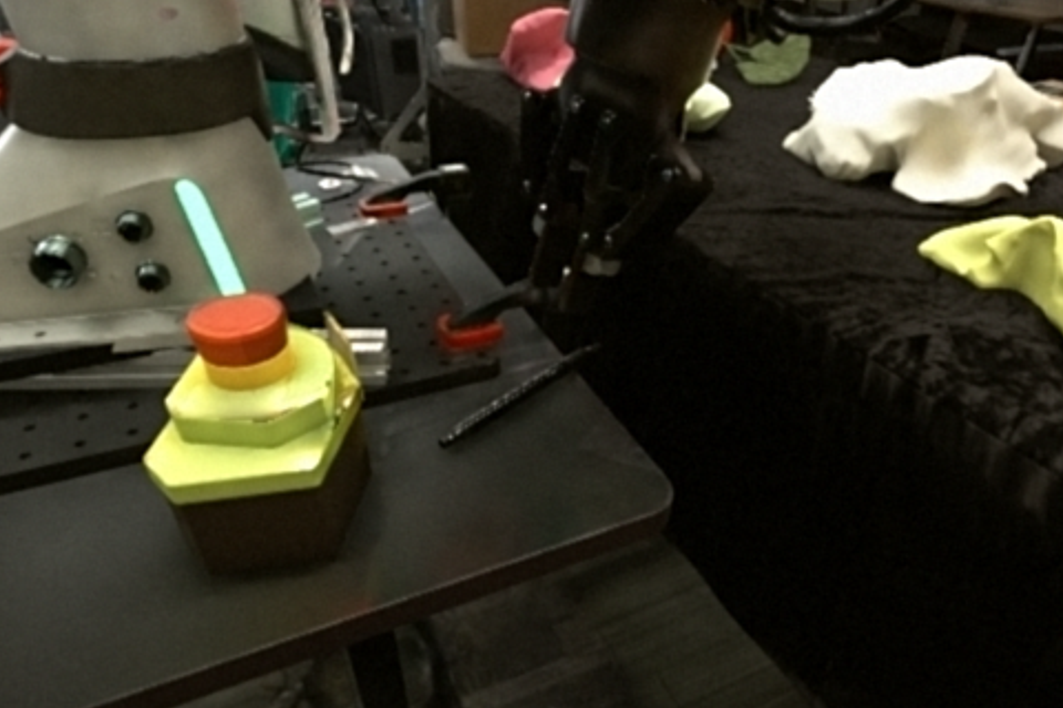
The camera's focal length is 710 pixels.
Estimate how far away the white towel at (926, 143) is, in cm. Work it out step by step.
Physical span ≈ 12.2 cm
Edge pixels: (926, 66), (926, 200)
Span in the image = 200 − 66 = 134 px
Distance = focal length × physical span ÷ span in the image = 710 × 12.2 ÷ 134 = 64.6 cm
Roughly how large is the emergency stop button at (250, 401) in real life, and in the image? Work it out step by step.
Physical span ≈ 12.8 cm
Edge pixels: (237, 292), (270, 568)
Span in the image = √((270 − 237)² + (568 − 292)²) = 278 px
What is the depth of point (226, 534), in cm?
31.5
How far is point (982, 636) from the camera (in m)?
0.412
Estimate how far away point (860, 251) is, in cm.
54.1
